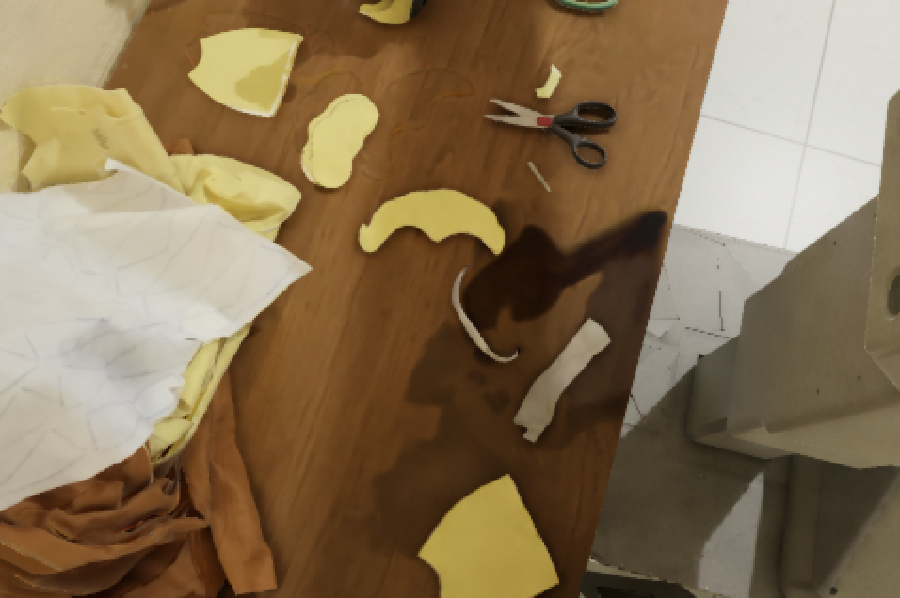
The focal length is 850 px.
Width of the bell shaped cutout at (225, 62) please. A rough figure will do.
About 10 centimetres.
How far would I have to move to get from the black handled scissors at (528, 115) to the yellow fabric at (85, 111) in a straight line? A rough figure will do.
About 42 centimetres.
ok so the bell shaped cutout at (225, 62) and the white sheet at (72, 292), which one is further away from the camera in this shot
The bell shaped cutout.
